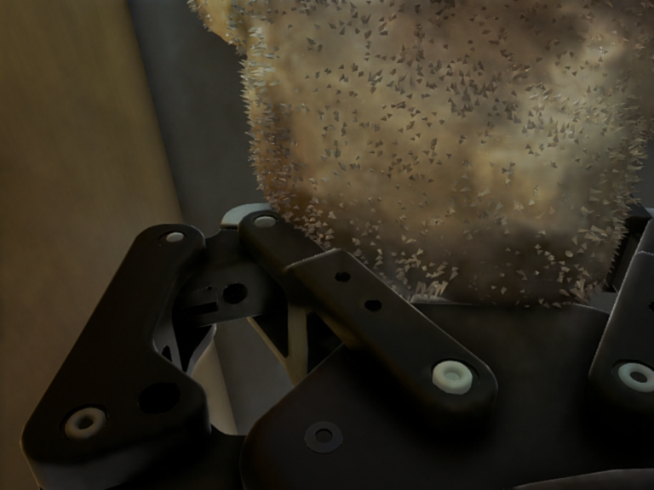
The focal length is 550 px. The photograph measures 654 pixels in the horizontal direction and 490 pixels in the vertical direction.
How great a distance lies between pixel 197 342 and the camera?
0.388 feet

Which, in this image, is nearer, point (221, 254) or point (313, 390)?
point (313, 390)

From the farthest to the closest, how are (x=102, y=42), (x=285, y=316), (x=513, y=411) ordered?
(x=102, y=42)
(x=285, y=316)
(x=513, y=411)

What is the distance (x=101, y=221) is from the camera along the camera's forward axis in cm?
16.4

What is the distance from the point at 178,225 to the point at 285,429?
57mm

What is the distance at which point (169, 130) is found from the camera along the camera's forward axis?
0.708ft

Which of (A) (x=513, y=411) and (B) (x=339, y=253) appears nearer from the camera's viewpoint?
(A) (x=513, y=411)

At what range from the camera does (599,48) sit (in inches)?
4.08

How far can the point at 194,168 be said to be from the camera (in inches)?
8.98

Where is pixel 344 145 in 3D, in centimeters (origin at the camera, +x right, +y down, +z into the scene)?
(0.3, -1.7, 9.5)

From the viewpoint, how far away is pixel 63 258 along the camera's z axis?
0.464 feet

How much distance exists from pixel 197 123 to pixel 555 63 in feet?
0.48

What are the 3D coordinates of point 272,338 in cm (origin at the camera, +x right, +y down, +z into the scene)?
(-1.2, 2.0, 11.9)

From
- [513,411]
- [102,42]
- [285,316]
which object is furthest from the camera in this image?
[102,42]

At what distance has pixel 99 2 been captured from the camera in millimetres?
161

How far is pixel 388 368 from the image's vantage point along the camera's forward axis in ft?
0.26

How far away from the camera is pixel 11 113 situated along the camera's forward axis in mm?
119

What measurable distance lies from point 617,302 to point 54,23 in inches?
5.51

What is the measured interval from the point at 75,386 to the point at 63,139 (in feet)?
0.28

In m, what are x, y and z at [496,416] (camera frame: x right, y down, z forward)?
(0.024, 0.024, 0.078)

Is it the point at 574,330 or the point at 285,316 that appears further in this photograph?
the point at 285,316
